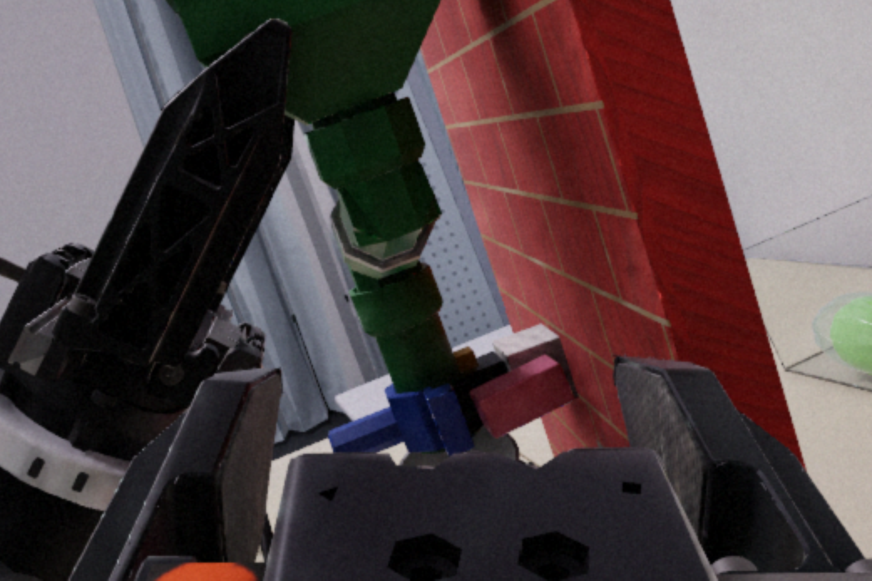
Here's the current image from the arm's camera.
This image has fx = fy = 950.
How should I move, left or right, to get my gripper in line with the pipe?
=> Left.
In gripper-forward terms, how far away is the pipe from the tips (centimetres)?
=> 12.7 cm.
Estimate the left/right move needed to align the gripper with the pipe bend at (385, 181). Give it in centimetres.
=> 1.5 cm to the left.
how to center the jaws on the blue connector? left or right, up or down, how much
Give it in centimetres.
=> 0.4 cm to the left, then 8.1 cm down.
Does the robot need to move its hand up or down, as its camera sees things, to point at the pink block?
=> Down.
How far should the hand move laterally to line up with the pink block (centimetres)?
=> 2.6 cm to the right.
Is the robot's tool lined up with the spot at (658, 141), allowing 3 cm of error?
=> No.
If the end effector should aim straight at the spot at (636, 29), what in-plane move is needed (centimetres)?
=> 3.7 cm to the right, then 5.5 cm up.
